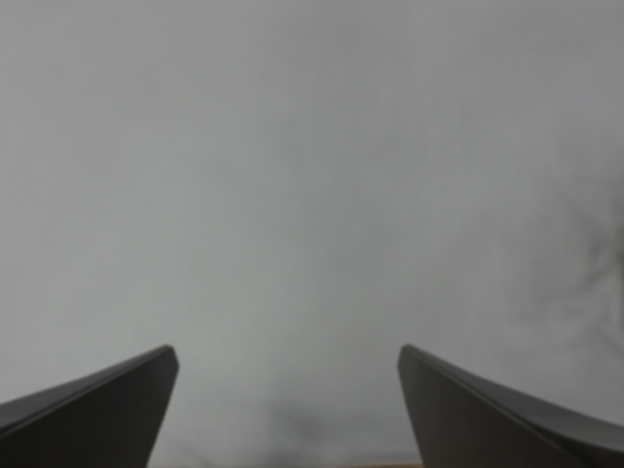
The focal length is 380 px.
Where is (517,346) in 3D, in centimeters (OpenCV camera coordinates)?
(22.3, 12.3, 42.0)

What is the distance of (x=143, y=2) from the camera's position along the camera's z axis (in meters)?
0.465

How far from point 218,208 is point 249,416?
215 millimetres

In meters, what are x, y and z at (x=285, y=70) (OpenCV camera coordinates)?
(-0.033, -0.201, 0.466)

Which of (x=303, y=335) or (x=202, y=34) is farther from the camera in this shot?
(x=202, y=34)

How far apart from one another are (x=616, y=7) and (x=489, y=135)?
0.307 meters

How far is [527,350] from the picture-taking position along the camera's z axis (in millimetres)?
420

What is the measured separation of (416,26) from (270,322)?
424mm

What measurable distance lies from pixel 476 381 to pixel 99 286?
0.391 meters

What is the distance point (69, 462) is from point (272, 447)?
0.341m

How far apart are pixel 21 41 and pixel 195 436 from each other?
1.574 feet

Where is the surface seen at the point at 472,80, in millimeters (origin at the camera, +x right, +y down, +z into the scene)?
(206, -199, 497)

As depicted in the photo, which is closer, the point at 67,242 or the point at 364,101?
the point at 67,242

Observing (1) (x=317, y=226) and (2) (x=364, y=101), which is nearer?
(1) (x=317, y=226)

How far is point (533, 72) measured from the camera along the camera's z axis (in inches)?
20.15

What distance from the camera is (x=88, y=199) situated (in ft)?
1.311

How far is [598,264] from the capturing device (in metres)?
0.456

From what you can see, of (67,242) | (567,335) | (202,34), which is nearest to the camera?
(67,242)

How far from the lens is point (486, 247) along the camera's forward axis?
1.454ft

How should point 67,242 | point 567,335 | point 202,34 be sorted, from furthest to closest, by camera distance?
point 202,34
point 567,335
point 67,242

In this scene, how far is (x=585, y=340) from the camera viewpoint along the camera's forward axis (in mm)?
431

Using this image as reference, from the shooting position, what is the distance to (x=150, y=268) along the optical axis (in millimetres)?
391

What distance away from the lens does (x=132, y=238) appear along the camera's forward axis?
15.58 inches
